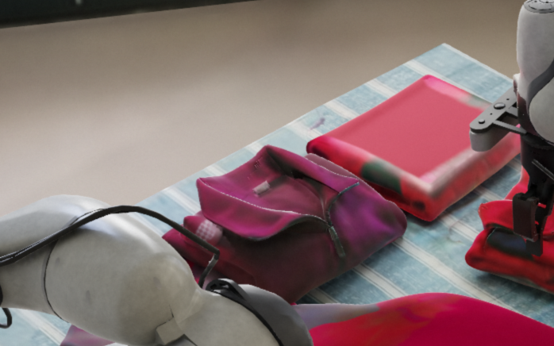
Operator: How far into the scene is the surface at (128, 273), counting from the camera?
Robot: 2.05 m.
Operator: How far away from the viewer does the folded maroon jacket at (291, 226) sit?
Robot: 3.09 m.
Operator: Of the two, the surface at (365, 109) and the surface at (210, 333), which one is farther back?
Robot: The surface at (365, 109).
